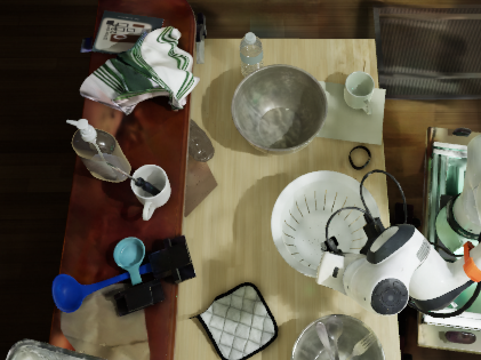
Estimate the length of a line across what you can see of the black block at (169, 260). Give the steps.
True span ≈ 12.3 cm
Endpoints: (138, 270), (190, 255)
Apparent span = sqrt((190 - 138)^2 + (270 - 255)^2) = 54 px
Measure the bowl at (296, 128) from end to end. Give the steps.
True span ≈ 25.2 cm
Endpoints: (247, 140), (312, 75)
Apparent span = sqrt((312 - 247)^2 + (140 - 75)^2) = 92 px
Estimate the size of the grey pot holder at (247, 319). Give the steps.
True span ≈ 16.7 cm
Endpoints: (217, 296), (260, 350)
Apparent span = sqrt((260 - 217)^2 + (350 - 296)^2) = 69 px
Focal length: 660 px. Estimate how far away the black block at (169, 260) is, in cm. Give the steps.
Depth = focal length * true span / apparent span = 660 * 12.3 / 54 = 150.3 cm
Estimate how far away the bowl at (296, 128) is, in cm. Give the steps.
Depth = focal length * true span / apparent span = 660 * 25.2 / 92 = 180.8 cm
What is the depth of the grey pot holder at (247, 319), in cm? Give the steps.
Depth = focal length * true span / apparent span = 660 * 16.7 / 69 = 159.7 cm
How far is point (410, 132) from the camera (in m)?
2.899
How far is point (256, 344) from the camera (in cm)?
159.6
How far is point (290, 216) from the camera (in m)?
1.701
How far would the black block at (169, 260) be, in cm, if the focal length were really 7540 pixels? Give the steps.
Depth = focal length * true span / apparent span = 7540 * 12.3 / 54 = 1717.4 cm
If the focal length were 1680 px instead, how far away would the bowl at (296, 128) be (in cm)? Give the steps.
Depth = focal length * true span / apparent span = 1680 * 25.2 / 92 = 460.2 cm
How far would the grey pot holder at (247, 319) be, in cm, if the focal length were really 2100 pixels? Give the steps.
Depth = focal length * true span / apparent span = 2100 * 16.7 / 69 = 508.3 cm
